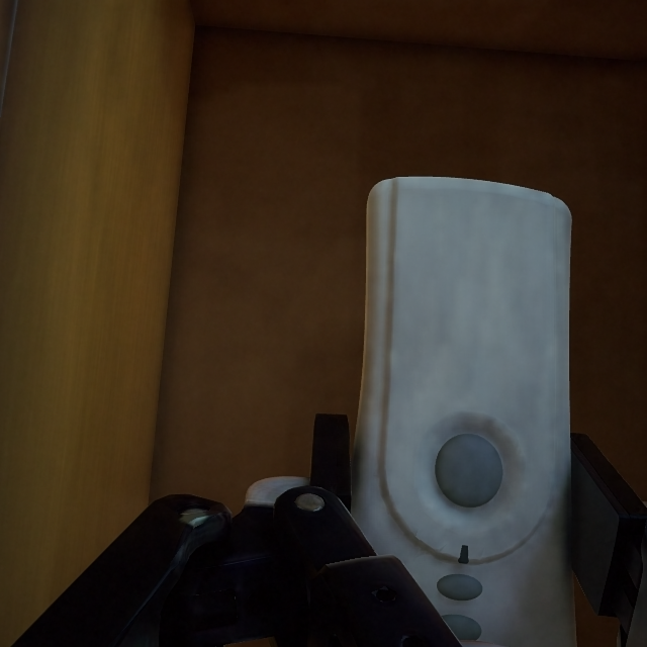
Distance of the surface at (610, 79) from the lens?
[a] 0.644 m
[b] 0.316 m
[b] 0.316 m
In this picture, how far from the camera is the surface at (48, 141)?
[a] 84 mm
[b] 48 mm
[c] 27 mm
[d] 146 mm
[d] 146 mm
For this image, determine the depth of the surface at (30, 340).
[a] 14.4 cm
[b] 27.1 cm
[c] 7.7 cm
[a] 14.4 cm
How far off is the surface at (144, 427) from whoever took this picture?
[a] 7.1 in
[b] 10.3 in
[b] 10.3 in
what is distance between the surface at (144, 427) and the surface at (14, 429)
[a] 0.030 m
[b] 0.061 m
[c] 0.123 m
[c] 0.123 m
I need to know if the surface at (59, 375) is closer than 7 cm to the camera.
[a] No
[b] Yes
[a] No
